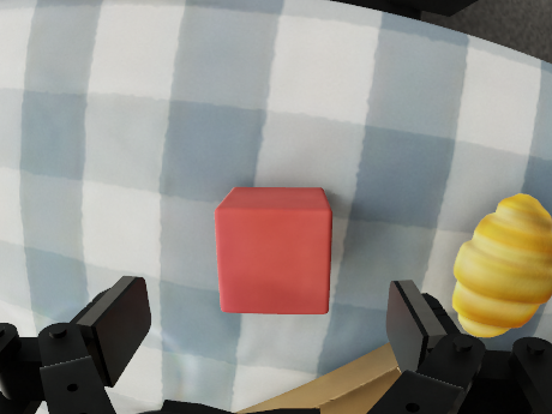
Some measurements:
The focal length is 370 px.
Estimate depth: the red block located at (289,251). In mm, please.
158 millimeters
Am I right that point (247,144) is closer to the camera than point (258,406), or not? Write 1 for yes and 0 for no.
1
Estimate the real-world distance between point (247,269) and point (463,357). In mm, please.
103 millimeters
